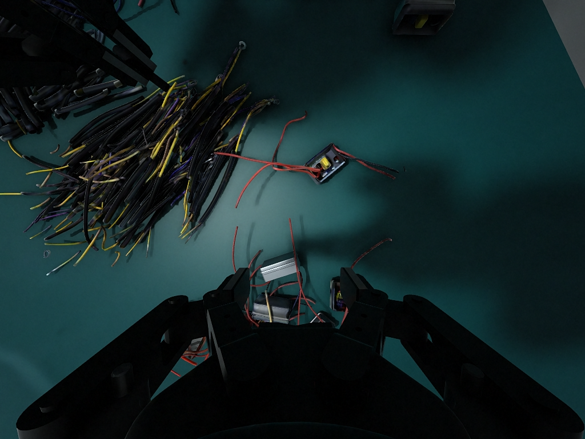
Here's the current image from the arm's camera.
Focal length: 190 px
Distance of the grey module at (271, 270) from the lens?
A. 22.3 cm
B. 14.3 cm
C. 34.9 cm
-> A.
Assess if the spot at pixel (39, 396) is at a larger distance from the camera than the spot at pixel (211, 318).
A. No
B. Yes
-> B.
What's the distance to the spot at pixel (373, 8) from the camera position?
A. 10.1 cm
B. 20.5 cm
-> B.
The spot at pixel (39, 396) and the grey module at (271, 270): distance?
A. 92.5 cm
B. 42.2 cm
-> B.
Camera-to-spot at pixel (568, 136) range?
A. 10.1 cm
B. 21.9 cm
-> B.
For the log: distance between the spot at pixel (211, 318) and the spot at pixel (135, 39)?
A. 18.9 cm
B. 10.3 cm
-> A.
